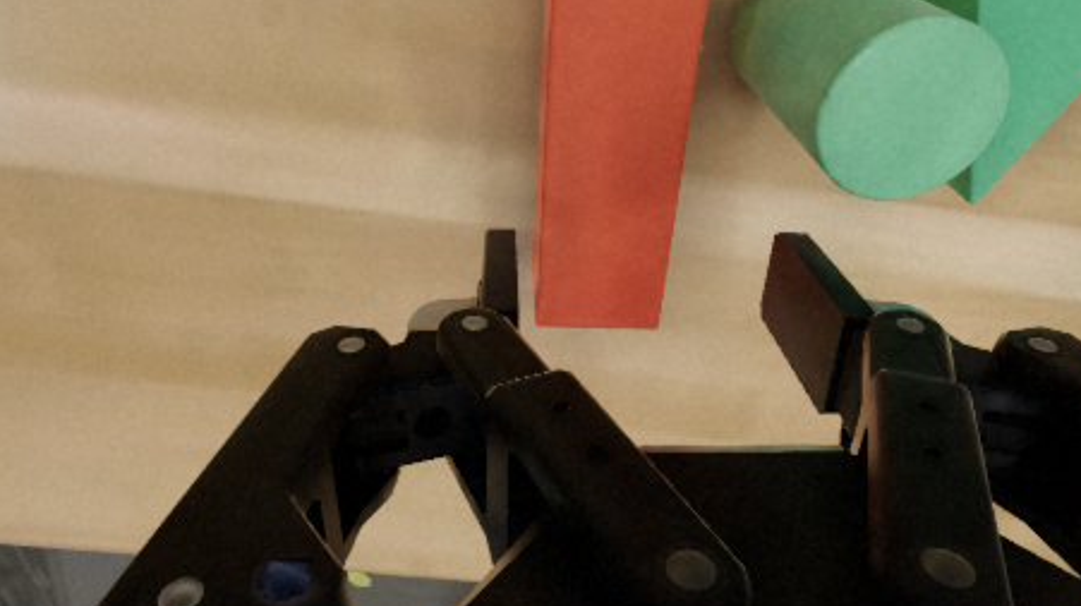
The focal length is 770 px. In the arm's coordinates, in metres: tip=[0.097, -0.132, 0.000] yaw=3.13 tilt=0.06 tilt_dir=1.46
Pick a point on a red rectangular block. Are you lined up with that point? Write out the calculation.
Red rectangular block: at (600, 192)
Where the gripper would land: (619, 192)
Offset right in the picture: about -0.005 m
Offset up in the picture: about 0.000 m
Picture right, in the arm's axes = (cos(yaw), sin(yaw)) = (cos(3.13), sin(3.13)) = (-1.000, 0.012)
Picture up, in the arm's axes = (-sin(yaw), cos(yaw)) = (-0.012, -1.000)
Move = offset right * picture right + offset up * picture up = -0.005 * (-1.000, 0.012) + 0.000 * (-0.012, -1.000) = (0.005, 0.000) m
New position = tip + move = (0.097, -0.132) + (0.005, 0.000) = (0.102, -0.132) m
Distance to move = sqrt(0.005^2 + 0.000^2) = 0.005 m
Lined up (within 0.02 m)? 0.005 < 0.02, so yes
